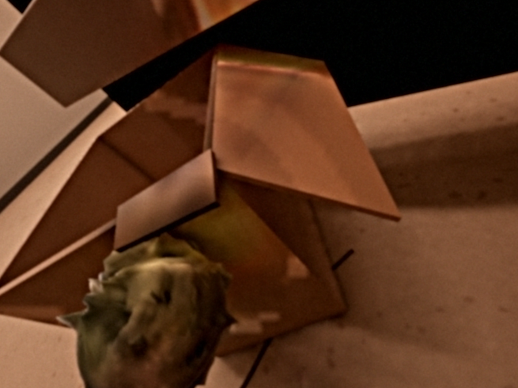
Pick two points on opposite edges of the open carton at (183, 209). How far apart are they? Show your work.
True span ≈ 43.3 cm
Edges: (90, 144), (335, 315)
Apparent span = √((335 − 90)² + (315 − 144)²) = 299 px
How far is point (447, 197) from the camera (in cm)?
35.3
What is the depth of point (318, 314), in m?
0.319
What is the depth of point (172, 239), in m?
0.143
